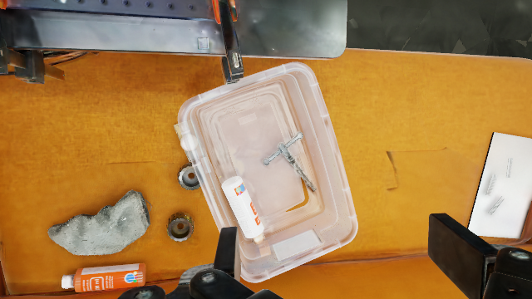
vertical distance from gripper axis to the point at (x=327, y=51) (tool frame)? Up: 112 millimetres.
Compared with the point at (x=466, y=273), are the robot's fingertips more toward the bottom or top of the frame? Top.
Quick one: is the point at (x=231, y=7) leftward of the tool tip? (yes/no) Yes.
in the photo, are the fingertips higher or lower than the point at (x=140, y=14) Lower.
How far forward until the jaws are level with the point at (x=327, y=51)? 350 millimetres.
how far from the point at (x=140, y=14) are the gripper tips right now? 368 millimetres.
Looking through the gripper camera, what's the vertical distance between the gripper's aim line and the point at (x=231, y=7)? Up: 162 millimetres.
